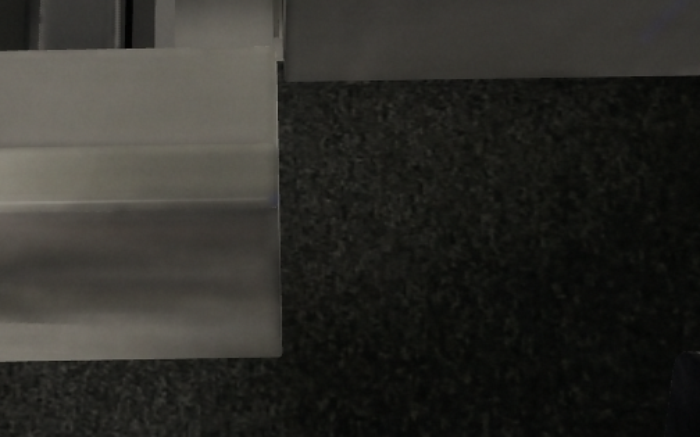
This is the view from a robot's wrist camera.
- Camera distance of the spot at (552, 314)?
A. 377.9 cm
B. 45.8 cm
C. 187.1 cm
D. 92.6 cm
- D
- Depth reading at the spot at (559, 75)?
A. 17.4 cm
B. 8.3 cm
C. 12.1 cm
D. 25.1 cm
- D
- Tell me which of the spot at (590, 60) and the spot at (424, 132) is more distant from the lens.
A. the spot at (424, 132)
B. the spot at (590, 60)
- A
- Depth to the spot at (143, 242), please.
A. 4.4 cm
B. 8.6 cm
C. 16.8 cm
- B
